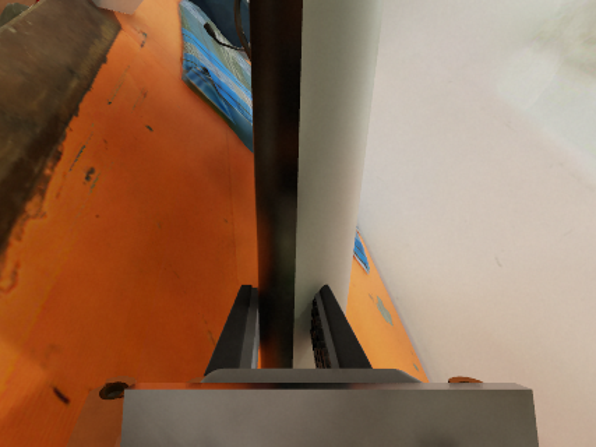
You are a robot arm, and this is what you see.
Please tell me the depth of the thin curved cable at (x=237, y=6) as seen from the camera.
32.4 cm
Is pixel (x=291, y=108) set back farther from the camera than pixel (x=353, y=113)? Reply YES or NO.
NO
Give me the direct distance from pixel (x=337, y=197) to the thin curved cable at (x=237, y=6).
25.8 cm
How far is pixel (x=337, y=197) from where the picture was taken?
14.1 cm
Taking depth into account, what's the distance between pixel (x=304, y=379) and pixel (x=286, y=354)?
11.4 cm
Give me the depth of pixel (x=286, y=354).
14.6 cm
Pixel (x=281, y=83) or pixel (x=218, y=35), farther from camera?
Pixel (x=218, y=35)
